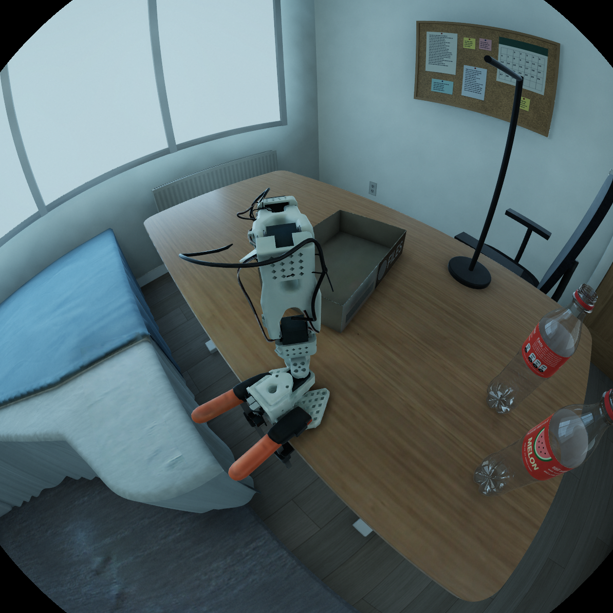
Tell me the distance from the viewpoint to the clear bottle at column 557, row 335. (Unit: millimeters) Return JSON.
=> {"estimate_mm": 207}
Figure out whether pixel column 323, row 280 or pixel column 416, row 340 is nearer the camera. Return JSON.
=> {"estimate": "pixel column 416, row 340"}
Pixel column 524, row 341 — depth (millimeters)? Return JSON.
=> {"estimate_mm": 425}
If you measured from the camera, would pixel column 425, row 307 or pixel column 531, row 124 be closer? Return JSON.
=> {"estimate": "pixel column 425, row 307"}
How far do you reckon the clear bottle at column 557, row 335 is from pixel column 323, row 280 (millimeters)? Return JSON.
=> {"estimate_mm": 447}
How far off is pixel column 524, row 341 from pixel column 425, row 307 (millimeters)? Return JSON.
=> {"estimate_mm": 238}
How far into the scene is pixel column 287, row 593, counting from the camera (millimeters)? Return JSON.
=> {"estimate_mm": 551}
what depth is pixel column 155, row 486 at
(Unit: millimeters) Return JSON.
=> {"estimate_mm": 444}
